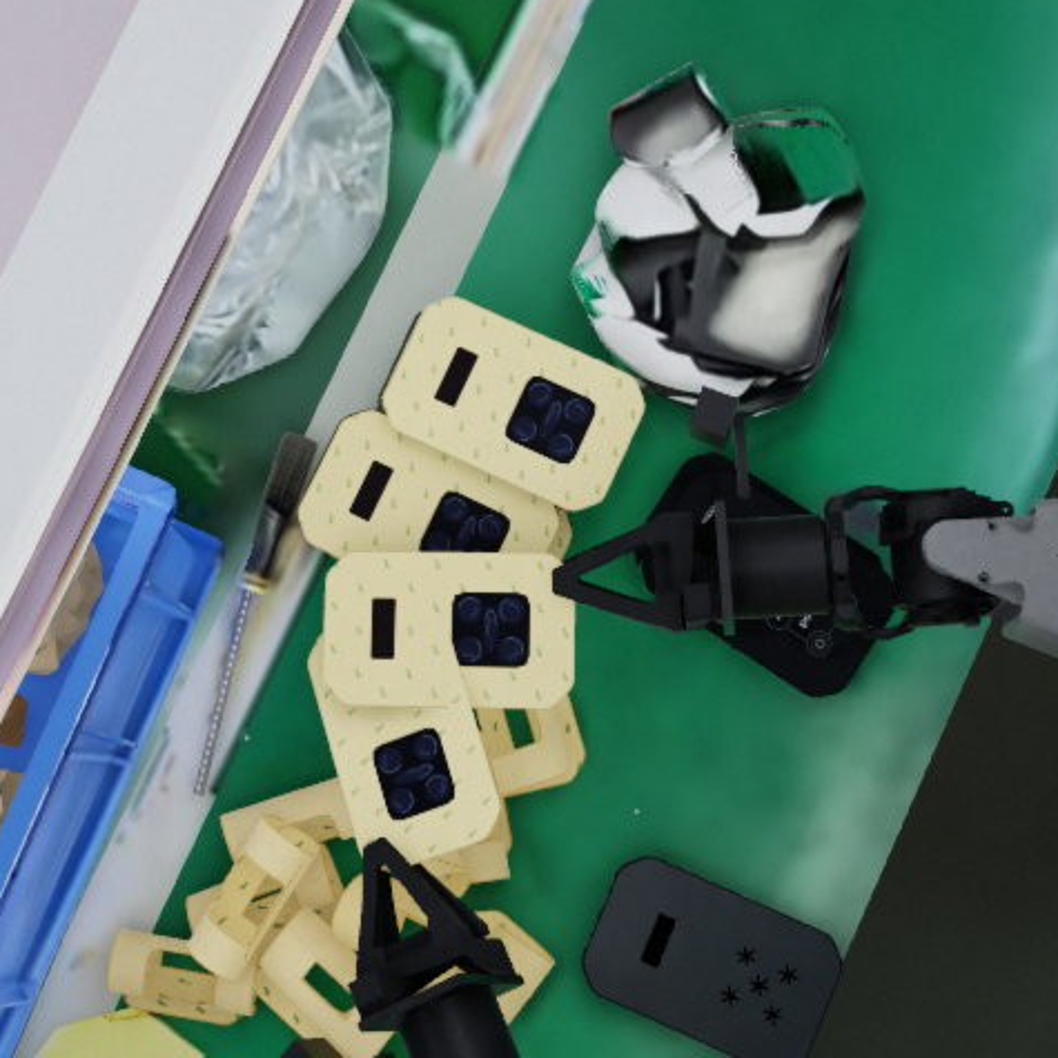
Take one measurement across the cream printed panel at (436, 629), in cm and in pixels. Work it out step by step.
Physical size ≈ 14.6 cm
Endpoints: (323, 628), (574, 631)
Size in the image = √((574 - 323)² + (631 - 628)²) = 251 px
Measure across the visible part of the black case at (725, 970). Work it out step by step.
Physical size ≈ 14.7 cm
Endpoints: (599, 914), (824, 1014)
Size in the image = √((824 - 599)² + (1014 - 914)²) = 246 px
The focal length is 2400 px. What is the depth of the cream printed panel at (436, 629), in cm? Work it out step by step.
Distance from the camera = focal length · physical size / size in the image = 2400 · 14.6 / 251 = 139.6 cm
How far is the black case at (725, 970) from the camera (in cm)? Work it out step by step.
Distance from the camera = focal length · physical size / size in the image = 2400 · 14.7 / 246 = 143.4 cm
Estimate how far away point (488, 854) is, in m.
1.468
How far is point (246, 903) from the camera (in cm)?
148.0
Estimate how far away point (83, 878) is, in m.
1.513
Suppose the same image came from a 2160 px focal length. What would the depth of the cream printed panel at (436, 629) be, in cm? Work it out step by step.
Distance from the camera = focal length · physical size / size in the image = 2160 · 14.6 / 251 = 125.6 cm
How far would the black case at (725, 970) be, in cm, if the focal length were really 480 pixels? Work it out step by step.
Distance from the camera = focal length · physical size / size in the image = 480 · 14.7 / 246 = 28.7 cm
